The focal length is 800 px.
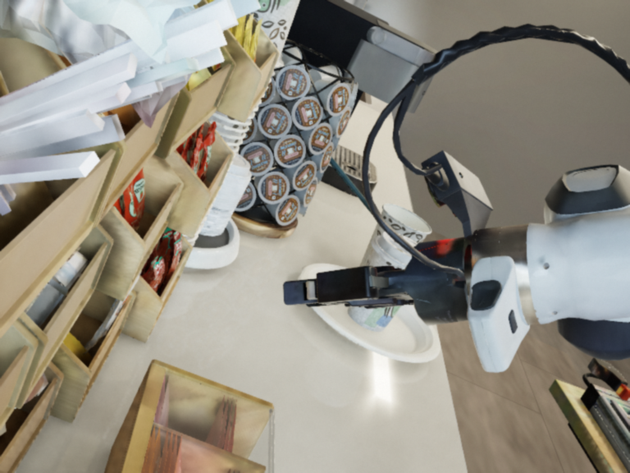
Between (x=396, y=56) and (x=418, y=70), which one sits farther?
(x=396, y=56)

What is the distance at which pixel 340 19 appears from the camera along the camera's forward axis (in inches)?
60.32

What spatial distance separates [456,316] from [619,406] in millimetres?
861

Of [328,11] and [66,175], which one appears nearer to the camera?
[66,175]

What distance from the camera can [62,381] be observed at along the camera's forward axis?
2.193 feet

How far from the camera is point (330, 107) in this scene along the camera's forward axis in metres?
1.17

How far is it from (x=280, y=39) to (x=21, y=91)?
0.67 meters

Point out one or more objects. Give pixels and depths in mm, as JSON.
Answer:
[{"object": "cable", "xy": [338, 170], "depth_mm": 1357}]

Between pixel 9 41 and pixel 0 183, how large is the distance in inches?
5.85

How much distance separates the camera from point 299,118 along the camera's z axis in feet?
3.82

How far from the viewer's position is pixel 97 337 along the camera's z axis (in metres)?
0.75

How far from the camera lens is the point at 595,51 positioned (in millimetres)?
615

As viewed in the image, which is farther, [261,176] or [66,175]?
[261,176]

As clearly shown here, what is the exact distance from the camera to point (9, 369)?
427mm

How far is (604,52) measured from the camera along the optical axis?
61.7 cm

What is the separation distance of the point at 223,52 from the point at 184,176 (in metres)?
0.13

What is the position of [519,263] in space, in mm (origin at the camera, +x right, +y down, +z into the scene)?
(167, 22, 653)

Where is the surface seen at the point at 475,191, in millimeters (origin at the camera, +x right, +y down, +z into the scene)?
(143, -40, 711)
